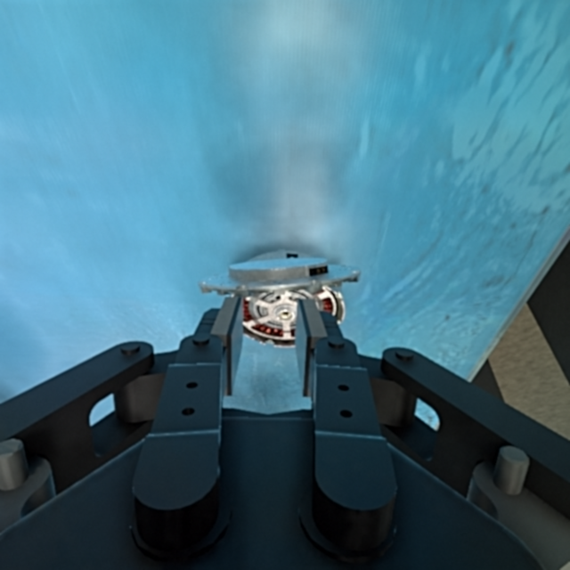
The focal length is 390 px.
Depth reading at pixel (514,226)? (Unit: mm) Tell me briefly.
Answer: Pixel (514,226) sits about 299 millimeters away.
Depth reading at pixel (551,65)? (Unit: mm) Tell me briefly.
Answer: Pixel (551,65) sits about 216 millimeters away.
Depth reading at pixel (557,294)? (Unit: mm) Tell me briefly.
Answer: Pixel (557,294) sits about 454 millimeters away.
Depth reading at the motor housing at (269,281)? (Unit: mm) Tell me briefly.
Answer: The motor housing at (269,281) sits about 204 millimeters away.
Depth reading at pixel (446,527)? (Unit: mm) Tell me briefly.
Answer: Pixel (446,527) sits about 61 millimeters away.
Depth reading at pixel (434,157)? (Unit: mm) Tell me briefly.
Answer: Pixel (434,157) sits about 257 millimeters away.
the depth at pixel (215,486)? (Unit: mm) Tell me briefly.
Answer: Close to 57 millimeters.
